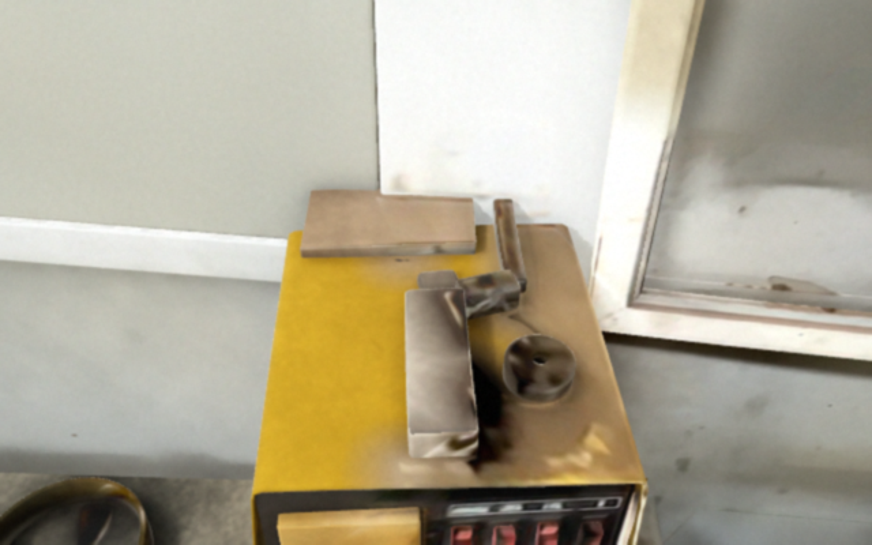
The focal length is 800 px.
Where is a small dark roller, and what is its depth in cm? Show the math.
Pixel: (525, 361)
Endpoints: (503, 368), (574, 368)
Apparent span = 574 − 503 = 71 px
Physical span ≈ 3.8 cm
Distance from the camera = focal length × physical span ÷ apparent span = 800 × 3.8 ÷ 71 = 42.8 cm
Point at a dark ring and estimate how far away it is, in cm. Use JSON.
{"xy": [119, 496], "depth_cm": 67.6}
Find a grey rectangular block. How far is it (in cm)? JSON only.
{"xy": [443, 397], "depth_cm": 40.6}
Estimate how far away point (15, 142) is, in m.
0.566
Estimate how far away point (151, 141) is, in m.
0.554
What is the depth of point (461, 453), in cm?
40.2
